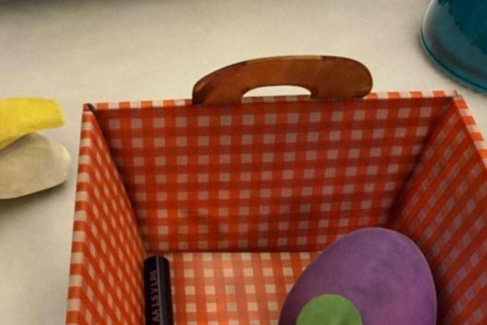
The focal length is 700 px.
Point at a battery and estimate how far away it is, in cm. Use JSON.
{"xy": [155, 300], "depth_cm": 34.3}
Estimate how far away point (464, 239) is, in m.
0.31
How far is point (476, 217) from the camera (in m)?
0.30
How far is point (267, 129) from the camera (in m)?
0.34
